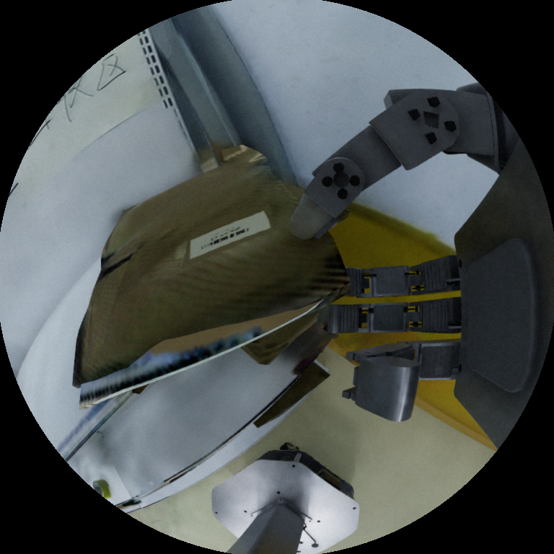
Could you tell me how far apart the flattened carton at (173,353) and pixel (424,365) really are? Spell it out.
one hundred forty-six millimetres
Please identify which of pixel (131,223) and pixel (241,340) is nearest the camera.
pixel (241,340)
how far pixel (131,223) from pixel (89,379)
Spell it out.
one hundred eighty-three millimetres
Need depth of the flattened carton at (173,353) from the camera. Spell it out.
eighty-three millimetres
Find the distance between pixel (456,264) and pixel (370,363). Spell it out.
ninety-nine millimetres
Could you figure out which of pixel (456,264) and pixel (358,395) is farther away?
pixel (456,264)
From the camera, how far is pixel (424,365)? Spell it out.
eighty-seven millimetres
Find the real distance, not the image one, between pixel (358,395) and pixel (241,340). Spell it out.
fifty-nine millimetres
